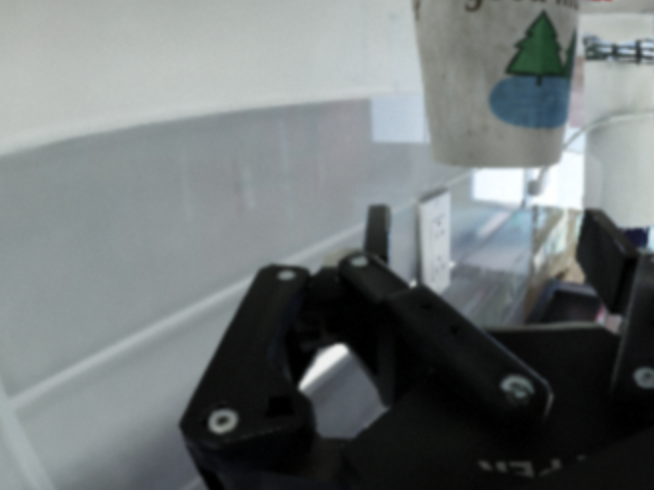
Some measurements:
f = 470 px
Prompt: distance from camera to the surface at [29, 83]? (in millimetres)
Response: About 151 mm.

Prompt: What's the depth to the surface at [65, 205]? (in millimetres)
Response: About 181 mm.

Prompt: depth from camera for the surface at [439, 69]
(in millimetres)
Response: About 175 mm.

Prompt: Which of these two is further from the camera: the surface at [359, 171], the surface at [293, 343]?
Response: The surface at [359, 171].

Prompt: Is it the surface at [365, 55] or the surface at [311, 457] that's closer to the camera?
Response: The surface at [311, 457].

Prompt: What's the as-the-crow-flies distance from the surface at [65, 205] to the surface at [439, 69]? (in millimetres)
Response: About 166 mm.

